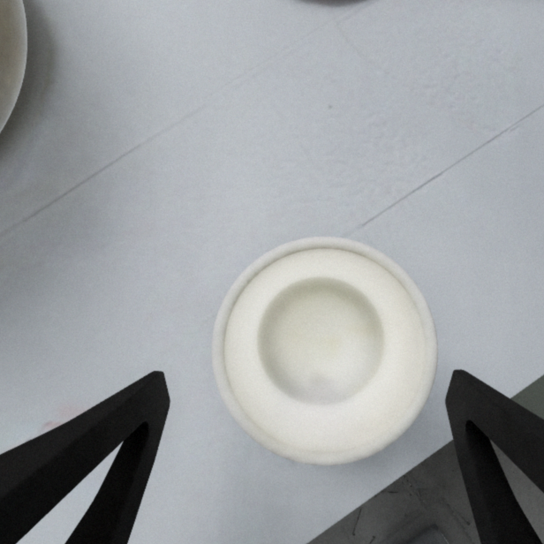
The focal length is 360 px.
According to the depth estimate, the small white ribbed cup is 16.3 cm from the camera.
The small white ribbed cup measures 6.3 cm across.
